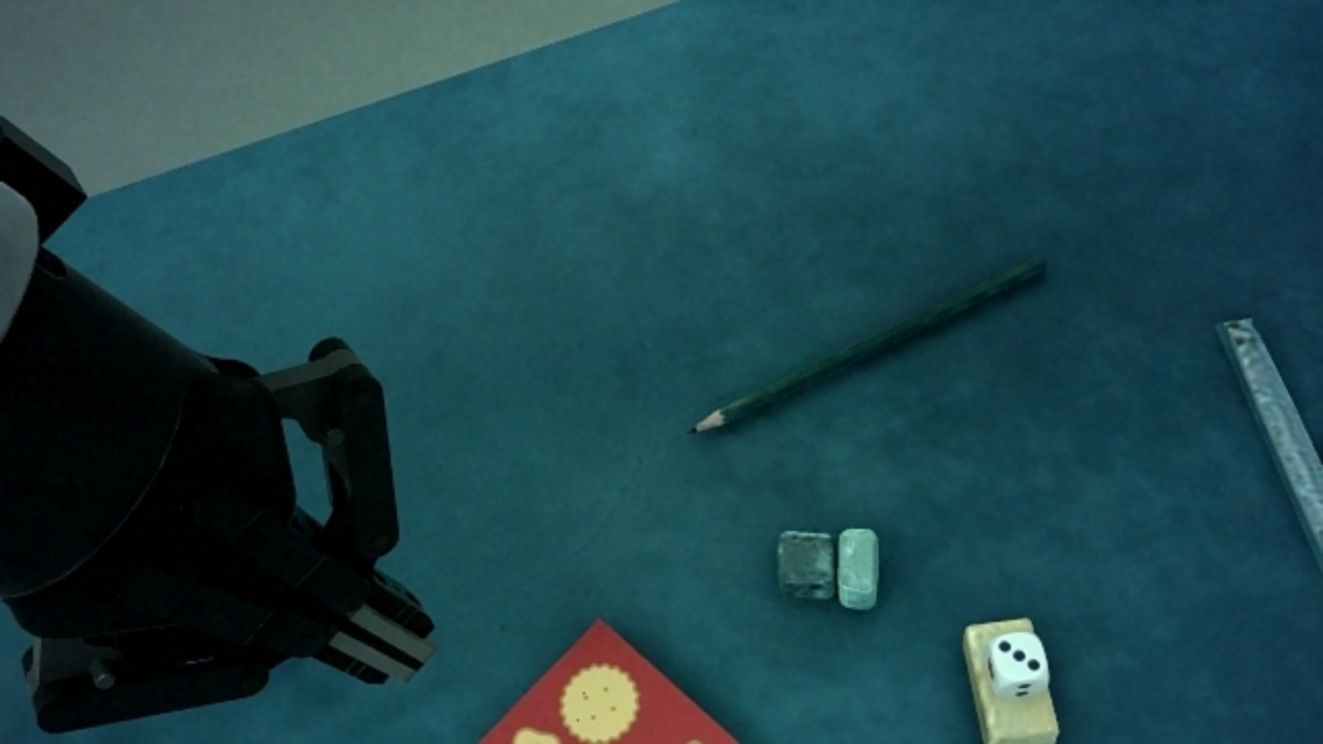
depth reading for the white die seen at (1011, 670): 0.420 meters
the white die seen at (1011, 670) grip opening: 0.020 meters
estimated depth of the green pencil seen at (885, 339): 0.535 meters
